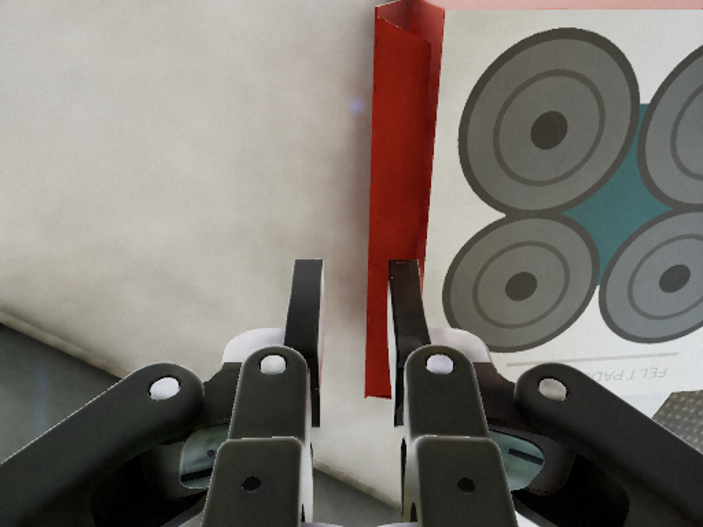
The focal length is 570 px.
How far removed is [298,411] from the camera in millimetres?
92

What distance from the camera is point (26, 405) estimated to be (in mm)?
182

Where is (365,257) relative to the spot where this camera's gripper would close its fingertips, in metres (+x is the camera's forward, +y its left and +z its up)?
(0.059, -0.004, 0.010)

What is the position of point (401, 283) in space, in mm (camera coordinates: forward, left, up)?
(132, -11, -5)

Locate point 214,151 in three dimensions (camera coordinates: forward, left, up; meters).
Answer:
(0.181, 0.043, 0.035)

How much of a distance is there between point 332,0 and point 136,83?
0.06m

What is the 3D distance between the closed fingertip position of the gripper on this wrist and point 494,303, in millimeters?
50

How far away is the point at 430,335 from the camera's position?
119 mm

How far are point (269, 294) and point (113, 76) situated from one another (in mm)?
87

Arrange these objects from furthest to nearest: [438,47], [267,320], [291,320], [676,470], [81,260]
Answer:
[267,320] → [81,260] → [438,47] → [291,320] → [676,470]

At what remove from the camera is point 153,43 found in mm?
164

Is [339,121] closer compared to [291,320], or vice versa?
[291,320]

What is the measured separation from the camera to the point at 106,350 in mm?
213

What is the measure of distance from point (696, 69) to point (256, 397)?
0.444 ft

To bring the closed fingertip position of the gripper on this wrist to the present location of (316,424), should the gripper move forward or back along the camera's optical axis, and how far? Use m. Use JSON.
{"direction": "back", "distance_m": 0.027}

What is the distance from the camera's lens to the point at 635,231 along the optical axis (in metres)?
0.17

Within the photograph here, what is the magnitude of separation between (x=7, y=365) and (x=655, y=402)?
26.1 cm

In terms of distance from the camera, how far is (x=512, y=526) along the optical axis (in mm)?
69

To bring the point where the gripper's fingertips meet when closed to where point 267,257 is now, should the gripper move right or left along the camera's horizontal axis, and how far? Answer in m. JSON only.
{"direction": "left", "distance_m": 0.031}

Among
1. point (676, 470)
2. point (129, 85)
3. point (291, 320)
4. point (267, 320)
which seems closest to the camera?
point (676, 470)

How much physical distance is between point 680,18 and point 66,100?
0.546 feet

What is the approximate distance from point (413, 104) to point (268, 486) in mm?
104

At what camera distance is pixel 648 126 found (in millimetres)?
152

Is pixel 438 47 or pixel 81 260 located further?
pixel 81 260

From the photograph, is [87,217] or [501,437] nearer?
[501,437]

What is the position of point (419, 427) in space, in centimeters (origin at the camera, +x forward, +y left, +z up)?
(8.9, -1.0, -2.5)

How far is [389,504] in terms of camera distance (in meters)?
0.27
